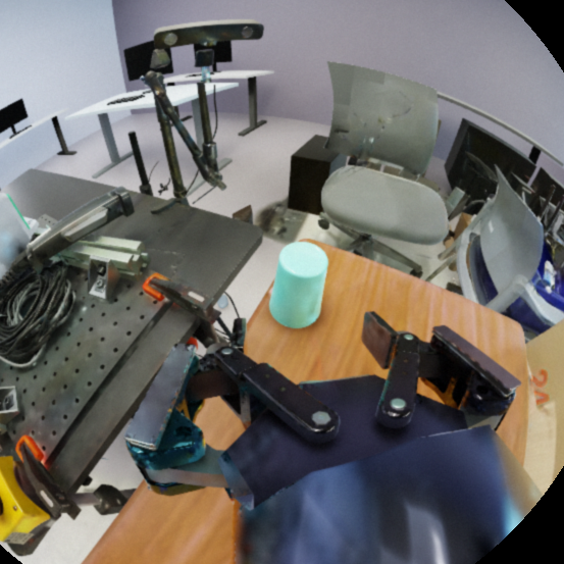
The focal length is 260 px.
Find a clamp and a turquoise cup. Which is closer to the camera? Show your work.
Clamp: at (27, 450), depth ≈ 14.8 cm
Turquoise cup: at (302, 283), depth ≈ 18.5 cm
Depths: 14.8 < 18.5
Closer: clamp
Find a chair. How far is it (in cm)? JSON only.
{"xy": [507, 213], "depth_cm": 43.5}
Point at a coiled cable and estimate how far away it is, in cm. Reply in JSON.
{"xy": [20, 300], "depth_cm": 26.9}
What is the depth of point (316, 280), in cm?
18.6
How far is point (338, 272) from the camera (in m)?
0.269
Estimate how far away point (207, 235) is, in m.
0.389
